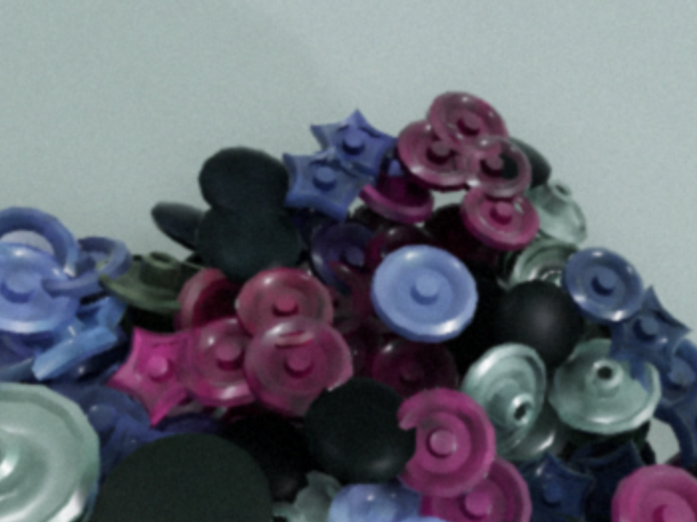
In this image, is the point at (556, 244) over 140 mm away from the camera?
Answer:
No.
How far is the point at (391, 210) to the point at (556, 244)? Tell me briefly.
Answer:
About 25 mm, straight-line.
I'd like the distance from the camera to the point at (279, 435). Answer in a sentence.
Answer:
It's 84 mm away.
Let me know whether the point at (692, 483) is farther from the camera than 100 mm.
Answer:
No.
I need to know: is the point at (391, 210) nearer the camera than the point at (56, 491) is?
Answer:
No.
What's the distance from my viewpoint to the point at (558, 202)? Tell me briefly.
Answer:
101 mm.
Estimate the distance between the camera and the point at (590, 373). Tell me briefly.
Answer:
Approximately 88 mm.
In the actual world, the point at (279, 435) is how far from the point at (56, 491)? Tell me briefly.
Answer:
roughly 24 mm
